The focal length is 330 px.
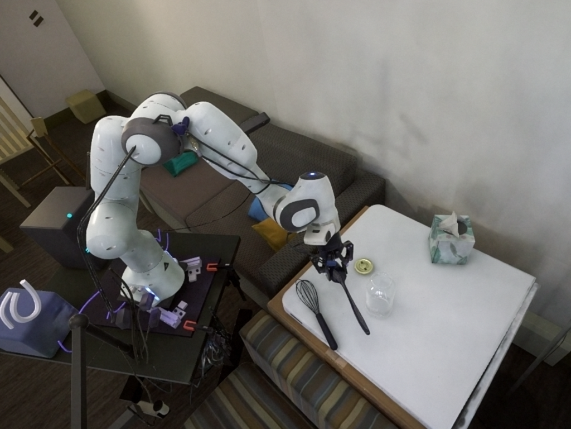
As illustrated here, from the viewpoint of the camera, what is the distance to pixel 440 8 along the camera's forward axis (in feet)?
3.268

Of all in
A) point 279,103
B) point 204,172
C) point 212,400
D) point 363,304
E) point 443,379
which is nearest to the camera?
point 443,379

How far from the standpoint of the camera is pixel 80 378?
0.674 meters

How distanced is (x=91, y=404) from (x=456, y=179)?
6.670 feet

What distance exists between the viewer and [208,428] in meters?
1.147

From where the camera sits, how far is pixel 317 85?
1.548 metres

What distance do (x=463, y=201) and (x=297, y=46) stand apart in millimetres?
976

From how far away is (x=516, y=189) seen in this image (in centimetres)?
117.0

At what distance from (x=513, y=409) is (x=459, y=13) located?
1522 mm

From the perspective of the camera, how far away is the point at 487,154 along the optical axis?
1169 mm

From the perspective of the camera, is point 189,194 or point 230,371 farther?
point 189,194

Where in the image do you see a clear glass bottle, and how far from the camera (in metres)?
(380,294), 0.968 metres

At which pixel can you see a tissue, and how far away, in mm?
(450, 226), 1084 mm

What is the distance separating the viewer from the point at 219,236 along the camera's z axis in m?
1.342

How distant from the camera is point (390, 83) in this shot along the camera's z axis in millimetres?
1269

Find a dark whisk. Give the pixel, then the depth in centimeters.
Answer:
[321,319], 106.5 centimeters

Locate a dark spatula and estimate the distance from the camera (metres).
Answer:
[340, 275], 1.029 metres

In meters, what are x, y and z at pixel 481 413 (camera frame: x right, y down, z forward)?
(0.825, 0.834, 1.404)

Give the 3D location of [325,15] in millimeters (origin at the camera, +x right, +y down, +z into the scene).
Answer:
(154, -769, 1290)

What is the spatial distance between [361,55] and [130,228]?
103.8 cm

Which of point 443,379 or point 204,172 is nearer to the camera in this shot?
point 443,379
